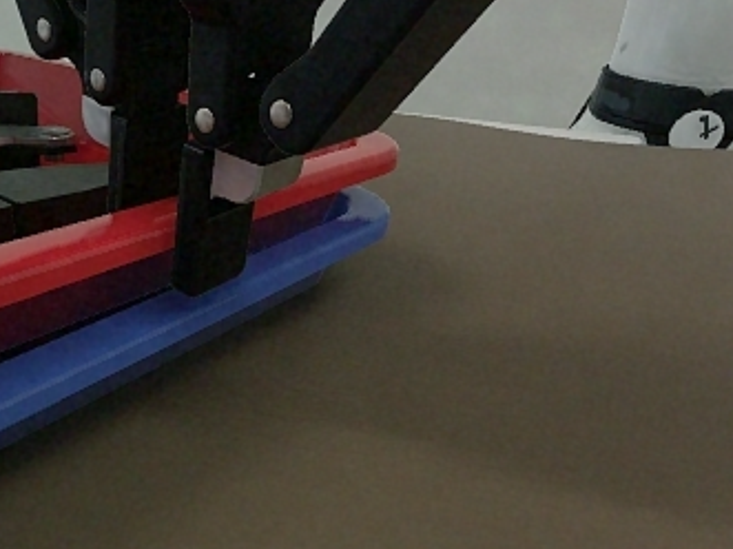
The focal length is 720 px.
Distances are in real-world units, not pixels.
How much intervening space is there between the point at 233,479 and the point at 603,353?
5.41 inches

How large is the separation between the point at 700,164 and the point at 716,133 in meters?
0.14

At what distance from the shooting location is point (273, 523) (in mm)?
155

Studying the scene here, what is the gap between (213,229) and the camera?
0.538 feet

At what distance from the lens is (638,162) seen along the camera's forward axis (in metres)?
0.50

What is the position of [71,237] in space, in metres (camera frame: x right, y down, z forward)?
(-0.060, -0.008, 0.141)

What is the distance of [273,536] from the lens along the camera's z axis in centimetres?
15.2

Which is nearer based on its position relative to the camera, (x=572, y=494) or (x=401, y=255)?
(x=572, y=494)

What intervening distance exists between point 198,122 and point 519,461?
0.378ft

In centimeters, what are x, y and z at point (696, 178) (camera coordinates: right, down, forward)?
(18.0, -5.1, 47.8)

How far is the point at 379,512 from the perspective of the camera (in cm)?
16.5

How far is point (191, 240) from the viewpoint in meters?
0.16

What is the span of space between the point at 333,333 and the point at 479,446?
6.7 centimetres

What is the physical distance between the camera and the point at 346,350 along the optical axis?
23.2 cm

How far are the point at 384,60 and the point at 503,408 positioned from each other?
0.12 meters

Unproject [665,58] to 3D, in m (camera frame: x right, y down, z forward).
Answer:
(0.209, -0.154, 0.621)

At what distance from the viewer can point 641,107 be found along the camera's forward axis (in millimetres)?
634

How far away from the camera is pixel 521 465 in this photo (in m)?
0.19

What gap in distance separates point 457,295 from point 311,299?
5.5 cm
